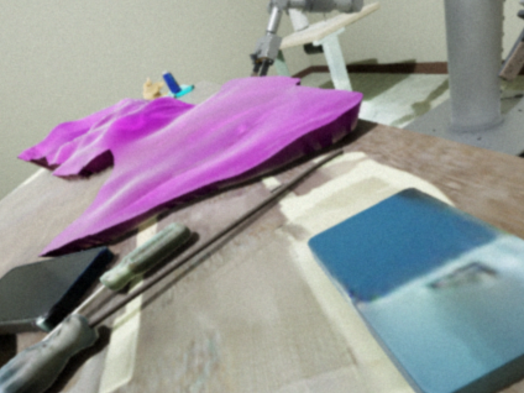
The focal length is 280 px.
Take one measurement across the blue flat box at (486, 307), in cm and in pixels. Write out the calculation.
Physical span ≈ 9.1 cm
Edge pixels: (423, 191), (523, 375)
Span in pixels = √((523 − 423)² + (375 − 191)²) = 209 px
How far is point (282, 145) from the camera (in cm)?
27.5
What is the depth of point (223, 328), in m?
0.160
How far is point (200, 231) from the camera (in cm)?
25.5
